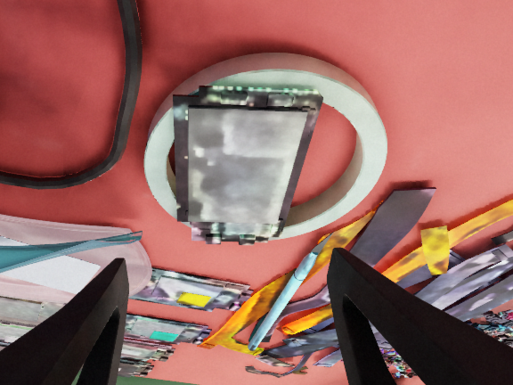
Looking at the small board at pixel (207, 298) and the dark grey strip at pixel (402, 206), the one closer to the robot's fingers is the dark grey strip.
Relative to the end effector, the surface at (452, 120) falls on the right.
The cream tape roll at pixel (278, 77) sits seven centimetres from the gripper's fingertips.
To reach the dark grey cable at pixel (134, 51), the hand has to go left.
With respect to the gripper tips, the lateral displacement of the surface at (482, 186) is thirteen centimetres right.
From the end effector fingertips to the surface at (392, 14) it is ten centimetres.
